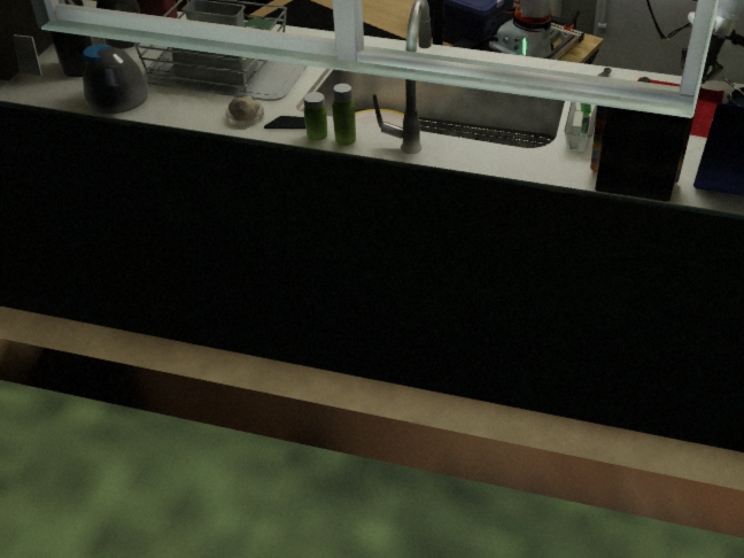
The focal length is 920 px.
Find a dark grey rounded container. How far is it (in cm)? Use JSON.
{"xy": [106, 84], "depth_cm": 258.2}
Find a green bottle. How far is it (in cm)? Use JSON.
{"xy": [343, 101], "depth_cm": 243.5}
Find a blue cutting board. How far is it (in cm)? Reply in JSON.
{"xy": [735, 146], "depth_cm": 223.3}
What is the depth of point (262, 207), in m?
2.70
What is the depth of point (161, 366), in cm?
310.7
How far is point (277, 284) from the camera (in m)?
2.89
